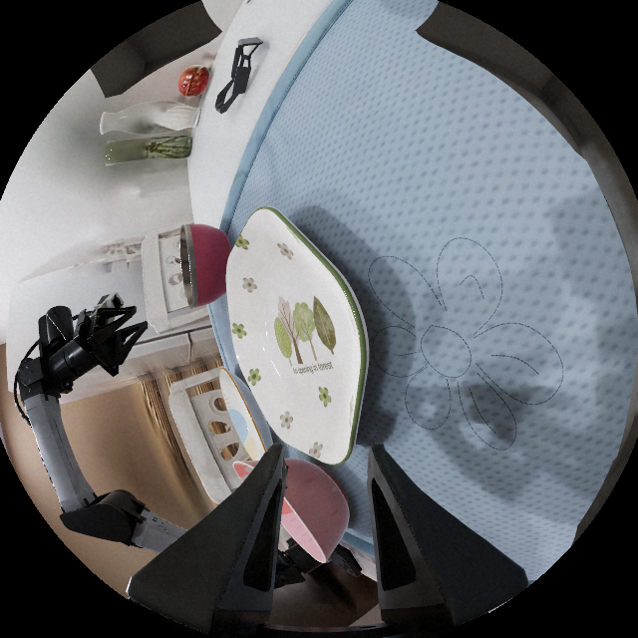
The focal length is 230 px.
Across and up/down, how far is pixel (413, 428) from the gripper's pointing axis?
2.0 inches to the right, then 0.7 inches down
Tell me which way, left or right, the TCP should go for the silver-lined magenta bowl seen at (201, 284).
left
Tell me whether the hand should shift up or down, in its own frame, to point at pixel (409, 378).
up
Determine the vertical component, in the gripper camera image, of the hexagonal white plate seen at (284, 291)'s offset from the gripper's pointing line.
1.5 inches up
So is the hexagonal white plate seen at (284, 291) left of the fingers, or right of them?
left
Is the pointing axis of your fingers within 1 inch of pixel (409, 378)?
no
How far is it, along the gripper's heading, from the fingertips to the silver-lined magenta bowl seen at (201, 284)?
about 7.6 inches
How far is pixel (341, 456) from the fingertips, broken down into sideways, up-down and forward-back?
0.4 inches to the right, then 1.6 inches down, then 1.1 inches forward
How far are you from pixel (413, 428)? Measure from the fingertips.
about 2.4 inches
